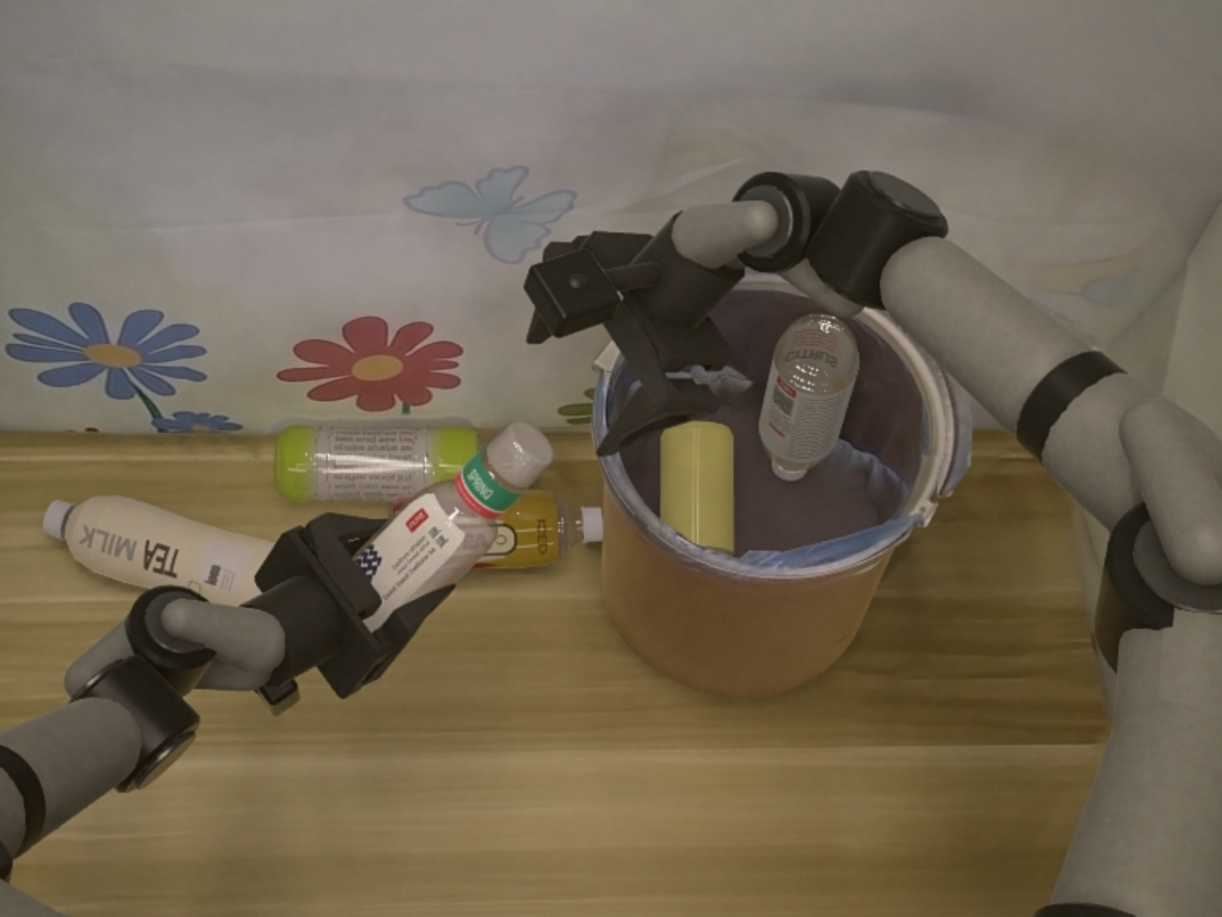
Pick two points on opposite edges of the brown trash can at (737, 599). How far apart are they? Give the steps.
Actual span ≈ 21.1 cm
Opposite edges: (601, 579), (862, 619)
Span in pixels = √((862 − 601)² + (619 − 579)²) = 264 px
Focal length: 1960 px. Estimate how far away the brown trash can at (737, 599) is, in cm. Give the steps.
Depth = focal length × actual span ÷ span in pixels = 1960 × 21.1 ÷ 264 = 156.7 cm
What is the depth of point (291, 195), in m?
1.370
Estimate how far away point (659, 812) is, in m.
1.543
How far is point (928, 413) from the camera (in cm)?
141.6
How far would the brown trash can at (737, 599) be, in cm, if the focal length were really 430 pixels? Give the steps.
Depth = focal length × actual span ÷ span in pixels = 430 × 21.1 ÷ 264 = 34.4 cm
